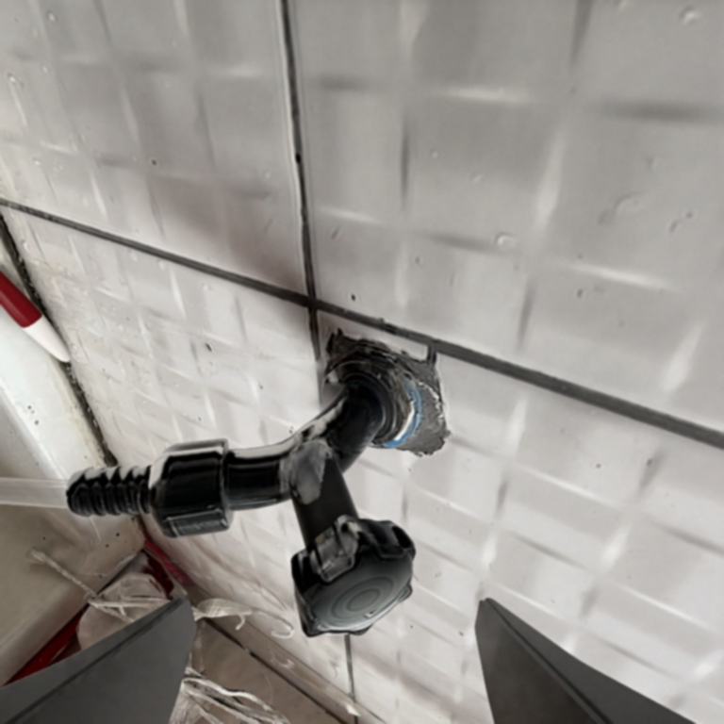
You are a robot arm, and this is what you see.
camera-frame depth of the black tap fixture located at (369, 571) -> Around 0.114 meters
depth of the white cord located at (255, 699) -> Around 0.324 meters
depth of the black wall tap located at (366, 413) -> Around 0.164 meters
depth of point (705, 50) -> Around 0.091 meters
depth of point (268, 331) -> Around 0.206 meters
